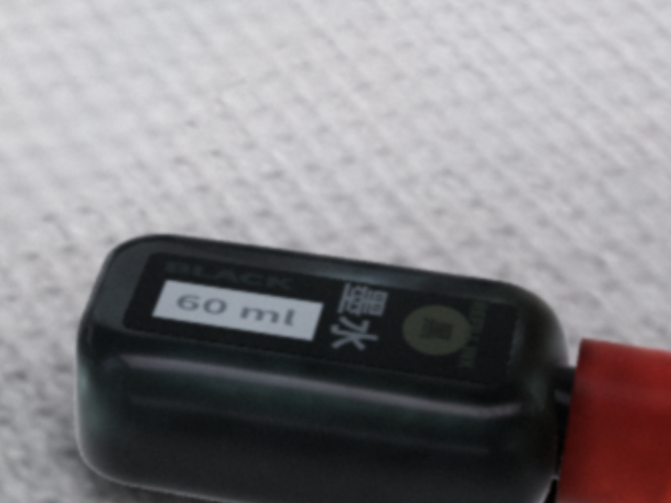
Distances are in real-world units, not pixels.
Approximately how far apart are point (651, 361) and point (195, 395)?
74mm

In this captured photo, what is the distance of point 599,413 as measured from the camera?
1.390ft

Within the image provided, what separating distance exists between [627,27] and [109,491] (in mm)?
201

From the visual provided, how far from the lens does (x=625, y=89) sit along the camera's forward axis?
56.0 cm

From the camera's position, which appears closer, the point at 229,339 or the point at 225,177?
the point at 229,339

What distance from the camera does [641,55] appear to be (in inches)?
22.54

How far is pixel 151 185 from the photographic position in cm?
51.6

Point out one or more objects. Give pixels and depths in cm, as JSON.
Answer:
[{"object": "black bottle", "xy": [355, 389], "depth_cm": 42.1}]

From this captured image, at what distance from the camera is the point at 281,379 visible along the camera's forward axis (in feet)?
1.385

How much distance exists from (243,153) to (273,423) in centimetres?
11.8

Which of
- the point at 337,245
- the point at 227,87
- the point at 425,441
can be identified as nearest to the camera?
the point at 425,441

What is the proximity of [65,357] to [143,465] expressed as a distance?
0.044 m

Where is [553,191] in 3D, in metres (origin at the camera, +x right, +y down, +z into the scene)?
(0.043, -0.012, 0.525)

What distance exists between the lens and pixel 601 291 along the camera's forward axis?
497 mm

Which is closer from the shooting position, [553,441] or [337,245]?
[553,441]

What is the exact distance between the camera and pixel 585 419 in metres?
0.423

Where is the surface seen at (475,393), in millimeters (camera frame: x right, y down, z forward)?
(22, 23, 421)

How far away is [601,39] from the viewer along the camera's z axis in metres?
0.577
